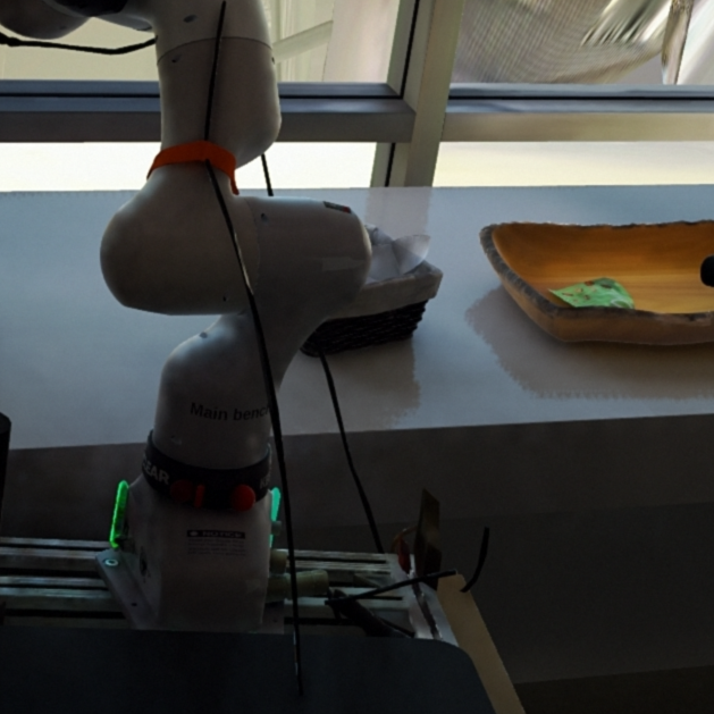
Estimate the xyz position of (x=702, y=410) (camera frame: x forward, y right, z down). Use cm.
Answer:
(301.7, 39.3, 6.1)

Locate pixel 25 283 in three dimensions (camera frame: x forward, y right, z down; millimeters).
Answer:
(3055, -382, -85)

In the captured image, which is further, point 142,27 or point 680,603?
point 680,603

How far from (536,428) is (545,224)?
1.439ft

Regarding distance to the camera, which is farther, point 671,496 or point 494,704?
point 671,496

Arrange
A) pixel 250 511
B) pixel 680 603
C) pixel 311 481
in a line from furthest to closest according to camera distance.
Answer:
1. pixel 680 603
2. pixel 311 481
3. pixel 250 511

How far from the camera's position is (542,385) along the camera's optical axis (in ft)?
9.887

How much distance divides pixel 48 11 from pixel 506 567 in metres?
1.352

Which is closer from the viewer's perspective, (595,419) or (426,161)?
(595,419)

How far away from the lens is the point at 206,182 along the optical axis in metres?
2.402

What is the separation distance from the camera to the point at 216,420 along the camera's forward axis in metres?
2.463

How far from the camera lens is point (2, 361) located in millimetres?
2868

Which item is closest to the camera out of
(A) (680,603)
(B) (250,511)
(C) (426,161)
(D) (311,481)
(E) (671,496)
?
(B) (250,511)

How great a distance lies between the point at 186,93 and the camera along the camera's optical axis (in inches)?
96.25

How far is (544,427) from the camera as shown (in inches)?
115.47

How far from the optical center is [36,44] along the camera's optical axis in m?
2.681

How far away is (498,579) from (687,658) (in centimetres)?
38.2

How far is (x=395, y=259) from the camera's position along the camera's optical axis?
3.079 meters

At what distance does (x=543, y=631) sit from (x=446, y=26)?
0.893 metres

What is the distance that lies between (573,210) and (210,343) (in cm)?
112.6

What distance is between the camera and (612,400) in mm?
3006

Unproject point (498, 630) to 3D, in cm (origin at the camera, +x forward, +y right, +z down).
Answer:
(379.0, 20.3, 39.1)

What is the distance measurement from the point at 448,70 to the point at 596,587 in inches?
31.00
